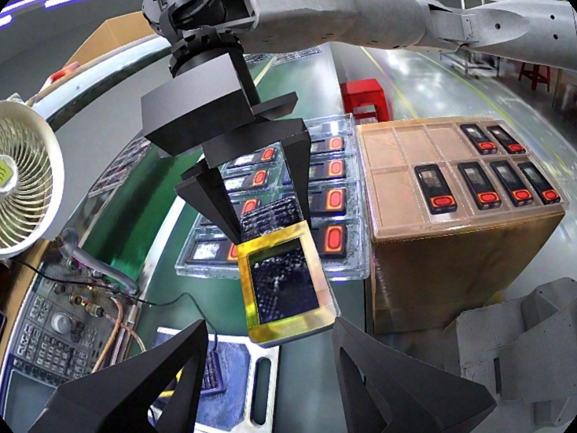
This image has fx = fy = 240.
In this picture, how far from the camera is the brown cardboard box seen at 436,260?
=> Around 411 millimetres
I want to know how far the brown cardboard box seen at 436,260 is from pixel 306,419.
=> Around 368 millimetres
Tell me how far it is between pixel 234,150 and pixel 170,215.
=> Around 471 millimetres
